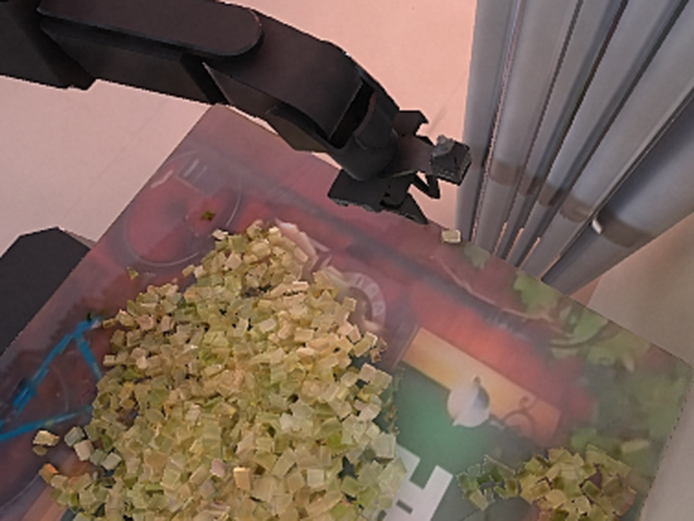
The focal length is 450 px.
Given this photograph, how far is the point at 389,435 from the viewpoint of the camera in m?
0.50

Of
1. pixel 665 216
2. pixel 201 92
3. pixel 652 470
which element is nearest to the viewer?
pixel 201 92

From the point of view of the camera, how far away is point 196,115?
5.219 ft

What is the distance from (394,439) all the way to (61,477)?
355 millimetres

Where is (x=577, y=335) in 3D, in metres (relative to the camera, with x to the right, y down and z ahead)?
(0.268, 0.088, 0.486)

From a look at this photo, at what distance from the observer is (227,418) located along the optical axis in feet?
1.71

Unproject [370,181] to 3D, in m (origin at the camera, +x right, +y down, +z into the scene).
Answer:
(0.025, -0.070, 0.400)

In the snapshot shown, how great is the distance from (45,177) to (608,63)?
1698 millimetres

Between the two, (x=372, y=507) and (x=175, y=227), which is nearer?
(x=372, y=507)

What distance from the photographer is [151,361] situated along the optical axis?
0.58 m

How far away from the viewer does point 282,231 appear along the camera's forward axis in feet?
1.96

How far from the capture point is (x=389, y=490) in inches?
19.07

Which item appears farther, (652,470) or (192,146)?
(192,146)

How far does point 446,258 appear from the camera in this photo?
54.3cm

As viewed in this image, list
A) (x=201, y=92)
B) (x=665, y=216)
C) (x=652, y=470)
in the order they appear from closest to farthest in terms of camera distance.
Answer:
(x=201, y=92), (x=652, y=470), (x=665, y=216)

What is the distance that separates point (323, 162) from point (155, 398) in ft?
1.10

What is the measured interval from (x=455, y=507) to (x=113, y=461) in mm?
370

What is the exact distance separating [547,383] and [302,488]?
279 mm

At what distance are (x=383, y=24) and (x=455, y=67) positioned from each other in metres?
0.30

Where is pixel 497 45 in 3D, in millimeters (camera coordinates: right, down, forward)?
(177, -252, 492)

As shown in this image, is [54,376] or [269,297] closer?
[269,297]

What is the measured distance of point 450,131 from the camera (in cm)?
138.8

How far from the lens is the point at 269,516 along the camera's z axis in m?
0.48
